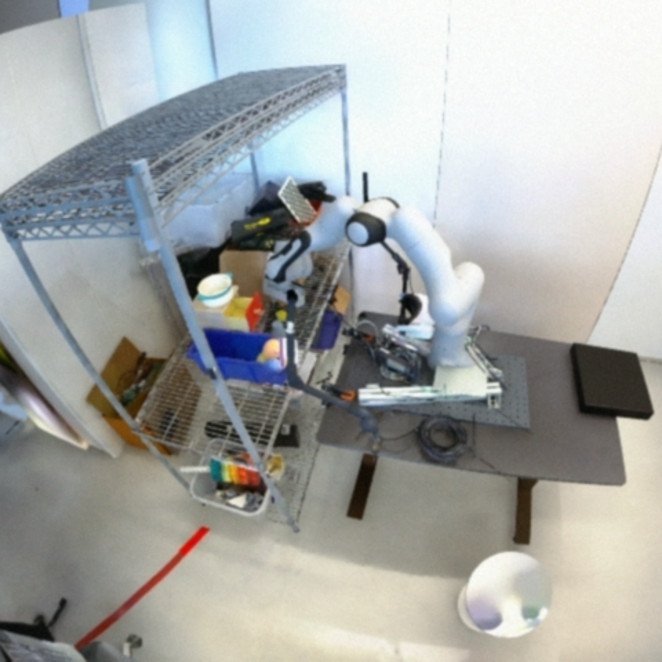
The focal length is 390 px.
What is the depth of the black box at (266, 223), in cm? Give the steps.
True size ≈ 25.3 cm
Edge pixels: (231, 234), (286, 217)
Apparent size = √((286 − 231)² + (234 − 217)²) = 58 px
Depth = focal length × true size / apparent size = 390 × 25.3 / 58 = 170.1 cm
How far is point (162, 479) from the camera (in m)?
1.753
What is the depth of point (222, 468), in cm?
144.6
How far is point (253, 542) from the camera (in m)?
1.548
